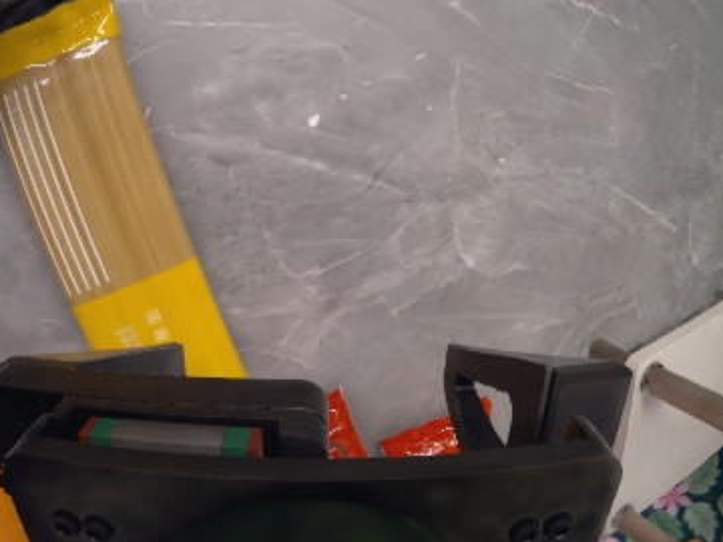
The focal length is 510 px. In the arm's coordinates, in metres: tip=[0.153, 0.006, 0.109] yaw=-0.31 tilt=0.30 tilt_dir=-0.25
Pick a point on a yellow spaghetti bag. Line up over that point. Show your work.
Yellow spaghetti bag: pixel (39, 83)
Going straight down, the gripper lands at: (248, 270)
Gap right in the image: about -0.111 m
Gap up in the image: about 0.109 m
Image right, in the arm's axes = (cos(yaw), sin(yaw)) = (cos(-0.31), sin(-0.31)) = (0.952, -0.305)
Image up, in the arm's axes = (-sin(yaw), cos(yaw)) = (0.305, 0.952)
Move = gap right * image right + gap up * image up = -0.111 * (0.952, -0.305) + 0.109 * (0.305, 0.952) = (-0.072, 0.138) m
New position = tip + move = (0.153, 0.006) + (-0.072, 0.138) = (0.081, 0.144) m
Distance to move = sqrt((-0.072)^2 + 0.138^2) = 0.156 m
Lined up to begin with (within 0.02 m)? 0.156 >= 0.02, so no
